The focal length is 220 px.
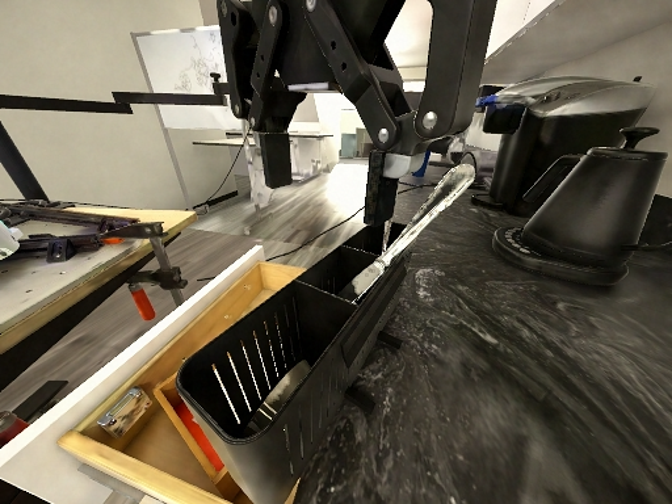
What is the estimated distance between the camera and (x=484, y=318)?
293 millimetres

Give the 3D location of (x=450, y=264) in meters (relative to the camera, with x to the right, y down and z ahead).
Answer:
(0.213, 0.023, 0.408)

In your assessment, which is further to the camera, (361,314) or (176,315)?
(176,315)

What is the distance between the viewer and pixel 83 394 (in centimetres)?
24.9

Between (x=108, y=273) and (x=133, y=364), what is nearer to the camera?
(x=133, y=364)

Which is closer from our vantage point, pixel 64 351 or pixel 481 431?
pixel 481 431

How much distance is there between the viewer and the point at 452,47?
0.067 meters

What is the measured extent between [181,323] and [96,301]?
5.42 inches

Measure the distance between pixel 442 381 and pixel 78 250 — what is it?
22.25 inches

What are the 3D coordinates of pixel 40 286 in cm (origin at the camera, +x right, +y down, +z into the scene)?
(-38.9, 4.6, 28.9)

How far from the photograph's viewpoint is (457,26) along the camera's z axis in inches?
2.54

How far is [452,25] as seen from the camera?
2.57 inches

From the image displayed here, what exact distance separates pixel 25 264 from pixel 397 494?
1.836 ft

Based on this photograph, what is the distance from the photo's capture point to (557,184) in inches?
22.83

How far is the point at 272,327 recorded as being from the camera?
0.167 m

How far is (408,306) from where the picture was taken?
12.21 inches

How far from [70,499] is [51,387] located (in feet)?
3.810

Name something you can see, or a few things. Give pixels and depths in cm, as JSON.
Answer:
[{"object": "table knife", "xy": [458, 183], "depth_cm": 18.2}, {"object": "black rack", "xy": [313, 298], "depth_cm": 17.3}, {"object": "kettle lid", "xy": [633, 137], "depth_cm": 31.6}, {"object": "black kettle", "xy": [575, 218], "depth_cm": 35.0}]
